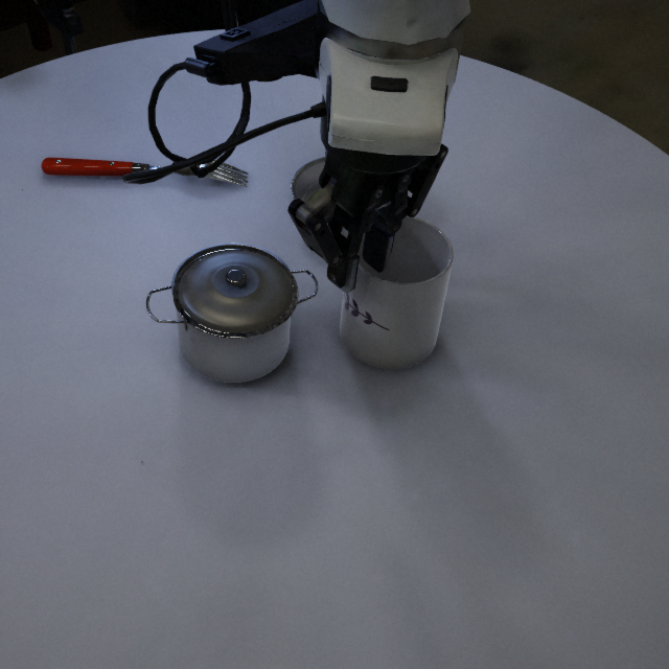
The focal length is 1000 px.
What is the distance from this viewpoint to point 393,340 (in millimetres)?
784

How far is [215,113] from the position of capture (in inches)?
40.55

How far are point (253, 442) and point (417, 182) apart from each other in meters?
0.229

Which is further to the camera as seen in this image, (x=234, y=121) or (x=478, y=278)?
(x=234, y=121)

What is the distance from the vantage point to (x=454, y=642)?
2.151 feet

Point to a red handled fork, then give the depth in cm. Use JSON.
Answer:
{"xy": [49, 166], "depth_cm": 93.6}

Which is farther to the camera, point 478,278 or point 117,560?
point 478,278

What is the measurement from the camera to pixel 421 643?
0.653 m

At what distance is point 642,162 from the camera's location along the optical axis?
102.2 centimetres

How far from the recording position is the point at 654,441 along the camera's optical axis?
779 mm

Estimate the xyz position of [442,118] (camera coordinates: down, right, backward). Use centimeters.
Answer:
(-11.9, 6.0, -55.1)

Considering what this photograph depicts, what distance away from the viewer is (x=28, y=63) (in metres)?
2.351

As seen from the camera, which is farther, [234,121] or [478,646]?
[234,121]

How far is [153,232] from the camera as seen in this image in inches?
35.52

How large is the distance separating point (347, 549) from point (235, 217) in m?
0.358

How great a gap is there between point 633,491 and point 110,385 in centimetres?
40.9

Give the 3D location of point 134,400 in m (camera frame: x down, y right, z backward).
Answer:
(0.051, -0.155, -0.772)

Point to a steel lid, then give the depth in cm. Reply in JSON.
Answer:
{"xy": [245, 286], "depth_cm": 75.1}

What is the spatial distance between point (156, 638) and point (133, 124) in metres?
0.554
